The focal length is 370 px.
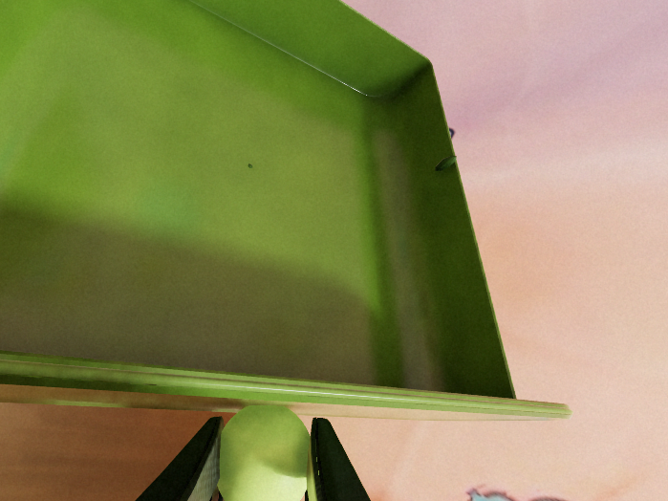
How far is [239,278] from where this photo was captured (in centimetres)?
13.7

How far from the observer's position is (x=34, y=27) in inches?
4.54

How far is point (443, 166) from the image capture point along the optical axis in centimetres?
19.5

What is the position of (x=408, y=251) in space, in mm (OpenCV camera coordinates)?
(38, -1, 196)

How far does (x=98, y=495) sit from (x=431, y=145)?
285 mm

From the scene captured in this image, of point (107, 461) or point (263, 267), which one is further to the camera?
point (107, 461)

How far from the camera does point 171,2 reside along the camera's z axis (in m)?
0.167

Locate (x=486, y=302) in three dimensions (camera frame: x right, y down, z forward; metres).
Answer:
(0.063, 0.020, 0.163)

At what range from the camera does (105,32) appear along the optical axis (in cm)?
13.8

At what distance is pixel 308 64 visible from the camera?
21.4 cm

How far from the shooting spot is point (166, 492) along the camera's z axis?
0.064 meters

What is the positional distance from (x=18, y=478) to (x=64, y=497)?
33mm

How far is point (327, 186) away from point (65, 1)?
13.5 centimetres

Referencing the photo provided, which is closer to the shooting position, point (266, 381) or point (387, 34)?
point (266, 381)

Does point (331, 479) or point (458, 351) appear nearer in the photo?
point (331, 479)

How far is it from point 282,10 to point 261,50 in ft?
0.076

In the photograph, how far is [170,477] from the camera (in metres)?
0.069
